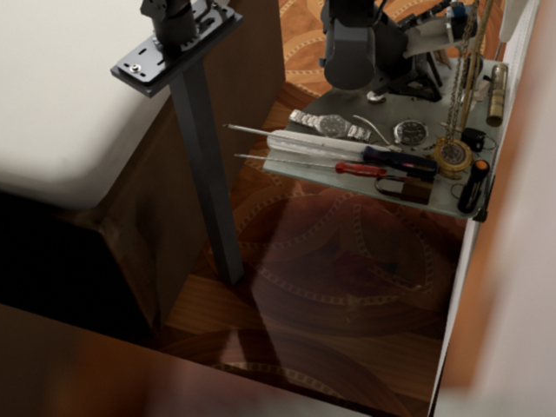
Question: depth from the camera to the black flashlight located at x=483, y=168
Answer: approx. 75 centimetres

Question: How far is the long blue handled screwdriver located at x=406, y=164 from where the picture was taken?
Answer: approx. 83 centimetres

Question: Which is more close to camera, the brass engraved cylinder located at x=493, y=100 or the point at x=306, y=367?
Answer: the brass engraved cylinder located at x=493, y=100

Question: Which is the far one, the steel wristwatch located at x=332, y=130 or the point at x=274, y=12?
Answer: the point at x=274, y=12

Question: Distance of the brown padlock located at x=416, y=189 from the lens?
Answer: approx. 82 centimetres

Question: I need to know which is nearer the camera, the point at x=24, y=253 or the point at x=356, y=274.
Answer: the point at x=24, y=253

